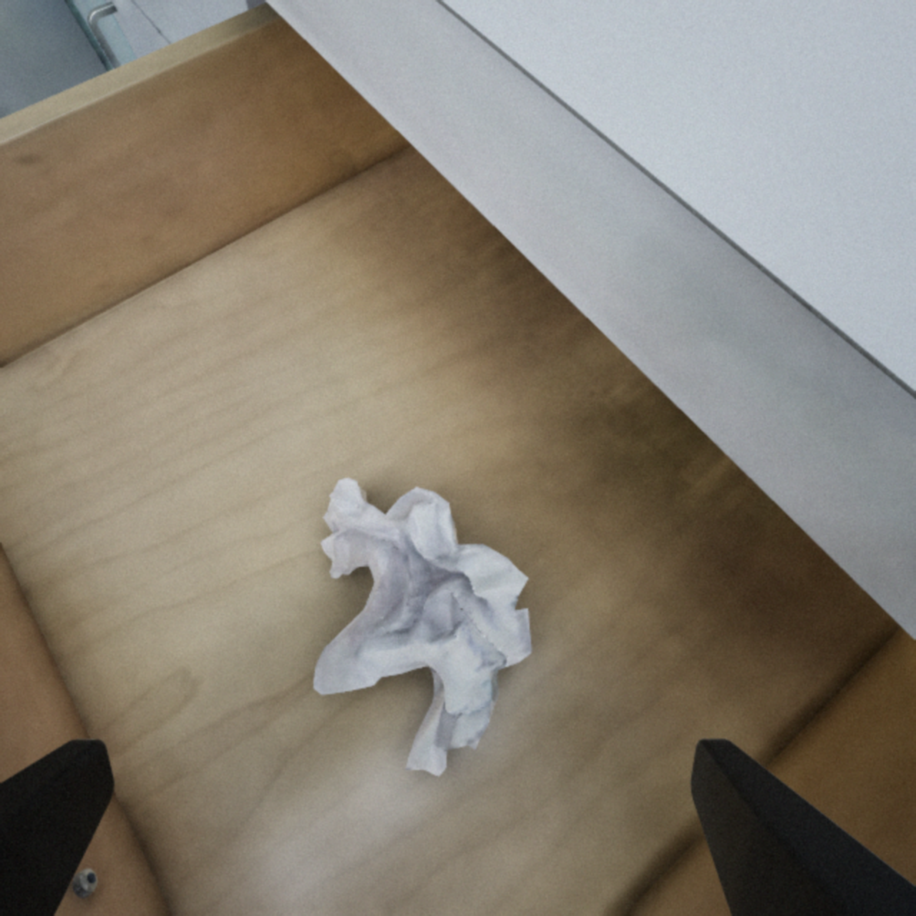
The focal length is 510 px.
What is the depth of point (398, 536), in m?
0.180
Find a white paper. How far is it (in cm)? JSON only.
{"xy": [454, 600], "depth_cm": 16.9}
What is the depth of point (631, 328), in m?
0.103
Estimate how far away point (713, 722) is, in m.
0.193
